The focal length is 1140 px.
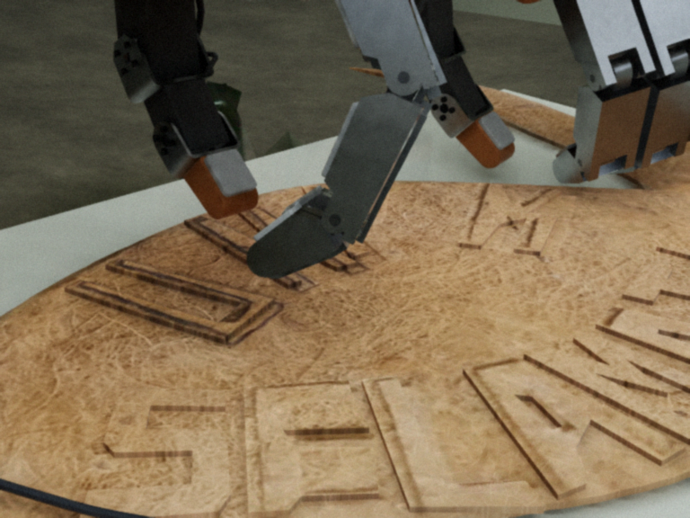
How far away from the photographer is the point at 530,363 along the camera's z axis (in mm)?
507

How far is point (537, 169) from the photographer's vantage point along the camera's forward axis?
0.755 metres

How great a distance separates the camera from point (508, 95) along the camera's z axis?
886mm

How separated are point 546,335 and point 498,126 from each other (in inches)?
9.11

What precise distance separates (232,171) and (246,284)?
5.9cm

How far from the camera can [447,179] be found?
2.399 feet

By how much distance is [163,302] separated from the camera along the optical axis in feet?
1.796

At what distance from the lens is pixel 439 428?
1.497 feet

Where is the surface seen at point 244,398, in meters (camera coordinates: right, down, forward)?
(-0.041, 0.058, 0.468)

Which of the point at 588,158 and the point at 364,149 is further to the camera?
the point at 588,158

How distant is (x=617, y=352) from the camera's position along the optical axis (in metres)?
0.514

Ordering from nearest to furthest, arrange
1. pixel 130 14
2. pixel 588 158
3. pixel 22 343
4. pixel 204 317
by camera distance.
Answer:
pixel 22 343
pixel 204 317
pixel 130 14
pixel 588 158

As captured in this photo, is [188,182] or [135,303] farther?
[188,182]

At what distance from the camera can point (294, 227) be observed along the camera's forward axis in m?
0.465

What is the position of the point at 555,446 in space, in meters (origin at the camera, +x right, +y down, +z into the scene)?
(0.082, 0.073, 0.442)

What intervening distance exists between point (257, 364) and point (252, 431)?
5.7cm

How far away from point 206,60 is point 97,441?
0.239m

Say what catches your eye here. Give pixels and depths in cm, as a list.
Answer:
- black cord (23, 489): 39.7 cm
